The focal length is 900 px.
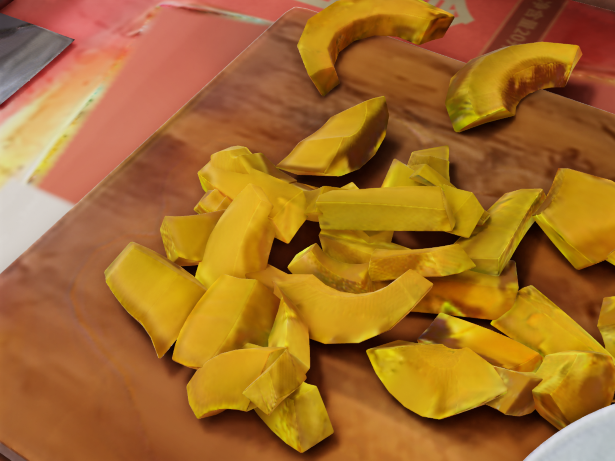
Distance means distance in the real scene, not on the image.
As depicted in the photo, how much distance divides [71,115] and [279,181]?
172 mm

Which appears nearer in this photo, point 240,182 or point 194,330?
point 194,330

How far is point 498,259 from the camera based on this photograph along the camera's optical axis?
0.369 meters

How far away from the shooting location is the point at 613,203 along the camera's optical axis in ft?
1.302

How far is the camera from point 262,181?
405mm

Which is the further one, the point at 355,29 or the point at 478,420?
the point at 355,29

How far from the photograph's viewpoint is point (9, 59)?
0.544 metres

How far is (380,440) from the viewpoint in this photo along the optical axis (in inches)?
13.49

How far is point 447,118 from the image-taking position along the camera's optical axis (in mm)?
461

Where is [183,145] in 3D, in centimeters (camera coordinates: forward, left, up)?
(46.0, 6.4, 4.4)

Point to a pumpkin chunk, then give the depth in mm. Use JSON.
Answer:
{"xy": [349, 134], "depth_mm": 420}

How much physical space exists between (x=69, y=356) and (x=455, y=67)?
254 mm

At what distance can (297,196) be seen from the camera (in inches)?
15.30

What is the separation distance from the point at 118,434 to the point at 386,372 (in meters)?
0.108

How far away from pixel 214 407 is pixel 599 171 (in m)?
0.218

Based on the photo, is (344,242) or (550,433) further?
(344,242)

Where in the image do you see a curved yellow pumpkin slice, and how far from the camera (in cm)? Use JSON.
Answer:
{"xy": [421, 19], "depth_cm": 49.5}

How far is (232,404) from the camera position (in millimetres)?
336

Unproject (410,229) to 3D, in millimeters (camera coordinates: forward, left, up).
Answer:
(381, -44, 0)
